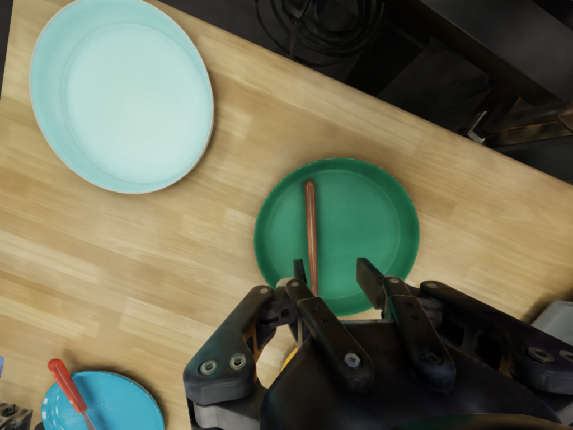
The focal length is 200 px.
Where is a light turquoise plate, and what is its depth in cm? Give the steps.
Location: (132, 89)
Opposite edges: (30, 96), (213, 96)
Apparent span = 213 - 30 = 183 px
Actual span: about 18.2 cm
Distance from the camera = focal length * actual span / apparent span = 200 * 18.2 / 183 = 19.9 cm
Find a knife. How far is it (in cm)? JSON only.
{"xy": [74, 398], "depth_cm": 26.6}
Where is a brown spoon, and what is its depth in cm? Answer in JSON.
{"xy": [310, 191], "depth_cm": 22.0}
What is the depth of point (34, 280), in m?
0.258
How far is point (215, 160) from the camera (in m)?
0.228
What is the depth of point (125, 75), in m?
0.212
